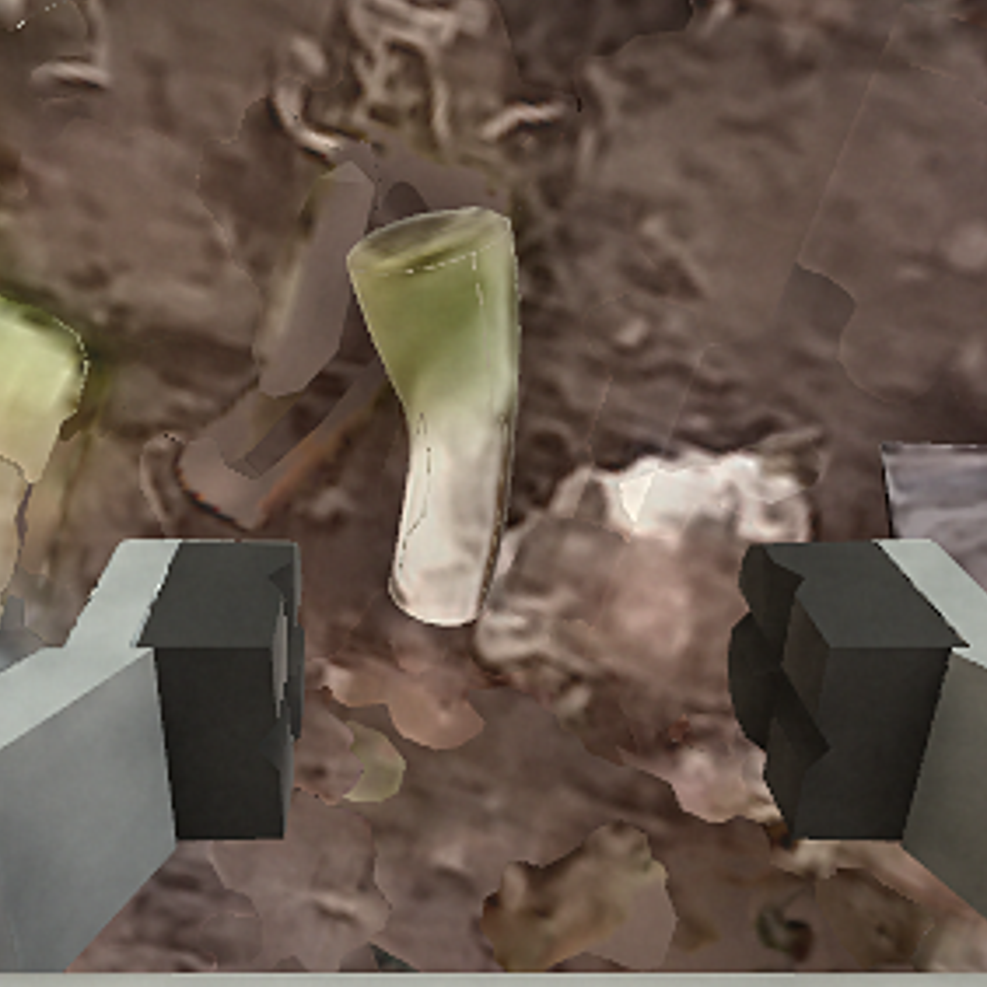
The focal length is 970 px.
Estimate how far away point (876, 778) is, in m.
0.071
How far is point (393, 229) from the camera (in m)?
0.123
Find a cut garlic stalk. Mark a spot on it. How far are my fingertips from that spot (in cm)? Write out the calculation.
Where the fingertips would meet: at (518, 601), depth ≈ 8.7 cm
Cut garlic stalk: at (442, 306), depth ≈ 11.2 cm
Forward = object depth − fingertip depth = 11.2 − 8.7 = 2.5 cm
Right of the fingertips ≈ -0.6 cm
Down from the fingertips ≈ -2.9 cm
Distance = √(forward² + right² + down²) = √(2.5² + (-0.6)² + (-2.9)²) = 3.9 cm
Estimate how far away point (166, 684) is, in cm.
6.8
